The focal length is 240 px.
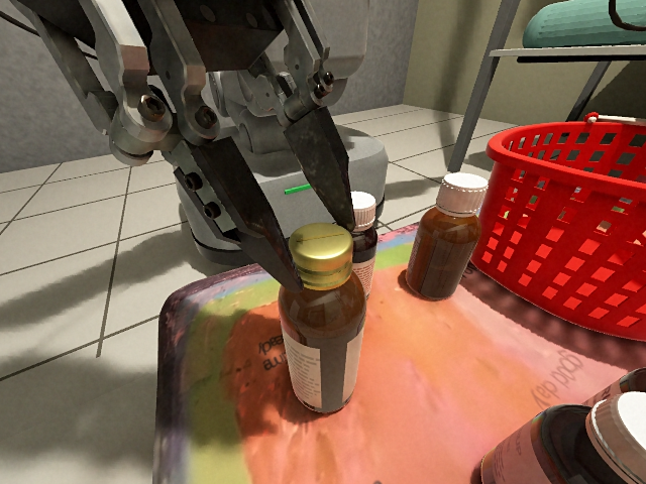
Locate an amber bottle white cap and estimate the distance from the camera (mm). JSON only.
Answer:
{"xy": [439, 270], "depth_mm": 231}

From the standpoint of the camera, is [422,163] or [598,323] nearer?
[598,323]

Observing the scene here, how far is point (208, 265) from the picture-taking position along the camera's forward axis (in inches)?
26.31

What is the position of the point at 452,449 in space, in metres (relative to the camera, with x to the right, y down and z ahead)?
(0.078, 0.129, 0.159)

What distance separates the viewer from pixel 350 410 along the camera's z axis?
0.173 meters

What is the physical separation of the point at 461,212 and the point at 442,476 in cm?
17.3

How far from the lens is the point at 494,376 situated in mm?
195

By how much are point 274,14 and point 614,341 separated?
0.331m

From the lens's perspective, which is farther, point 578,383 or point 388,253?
point 388,253

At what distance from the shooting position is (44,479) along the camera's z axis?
31.6 centimetres

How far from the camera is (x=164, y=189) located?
1.065 metres

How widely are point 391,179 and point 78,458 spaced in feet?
3.878

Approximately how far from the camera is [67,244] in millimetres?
740

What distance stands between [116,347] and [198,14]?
63.6 centimetres

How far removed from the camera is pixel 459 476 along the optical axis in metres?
0.149

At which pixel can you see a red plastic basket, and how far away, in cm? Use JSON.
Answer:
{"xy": [531, 250], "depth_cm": 22.8}

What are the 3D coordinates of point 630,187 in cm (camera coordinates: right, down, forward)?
(17.9, -3.2, 16.1)

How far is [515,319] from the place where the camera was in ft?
0.778

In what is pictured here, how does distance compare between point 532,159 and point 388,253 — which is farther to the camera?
point 388,253
